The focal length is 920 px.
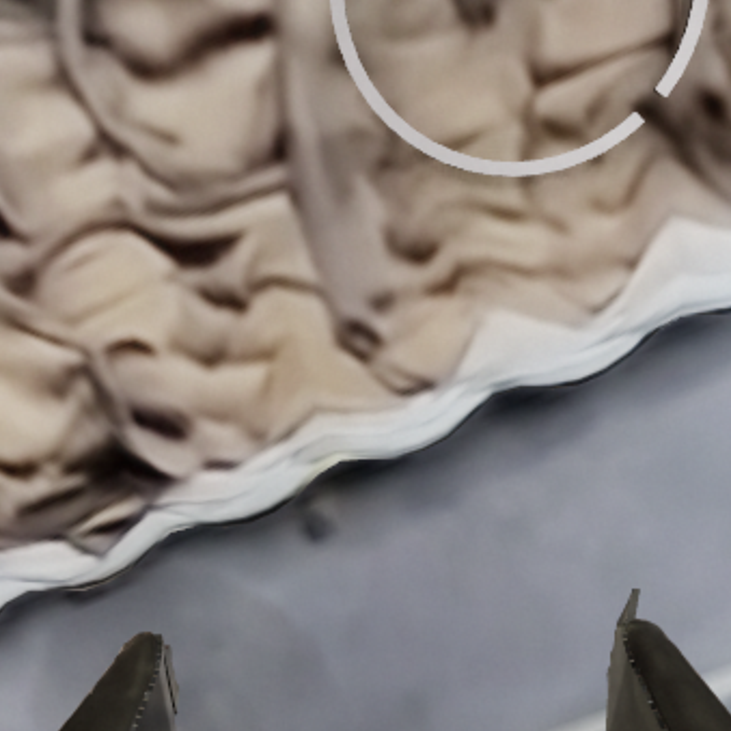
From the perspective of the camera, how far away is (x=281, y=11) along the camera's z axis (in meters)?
0.166

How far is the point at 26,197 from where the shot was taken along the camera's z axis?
0.558ft

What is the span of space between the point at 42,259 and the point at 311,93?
0.191ft

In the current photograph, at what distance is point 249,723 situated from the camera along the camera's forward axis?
0.209 metres

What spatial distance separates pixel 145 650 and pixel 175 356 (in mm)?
85

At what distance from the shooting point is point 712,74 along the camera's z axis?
161 millimetres

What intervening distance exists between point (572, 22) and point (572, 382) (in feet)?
0.224

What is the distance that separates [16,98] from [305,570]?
110 millimetres

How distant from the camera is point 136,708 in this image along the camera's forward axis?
0.088 metres

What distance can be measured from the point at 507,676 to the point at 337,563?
45 millimetres

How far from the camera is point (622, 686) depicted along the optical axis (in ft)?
0.313

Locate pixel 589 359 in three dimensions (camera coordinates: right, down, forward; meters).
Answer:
(0.044, -0.001, 0.178)

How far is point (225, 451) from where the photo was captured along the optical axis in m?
0.176

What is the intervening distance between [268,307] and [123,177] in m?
0.036

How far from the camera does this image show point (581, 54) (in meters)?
0.161

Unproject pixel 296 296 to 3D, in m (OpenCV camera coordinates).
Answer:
(-0.013, -0.013, 0.174)

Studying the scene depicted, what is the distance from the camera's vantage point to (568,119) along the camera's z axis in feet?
0.543

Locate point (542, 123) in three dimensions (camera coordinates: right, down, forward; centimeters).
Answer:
(3.2, -4.4, 16.7)
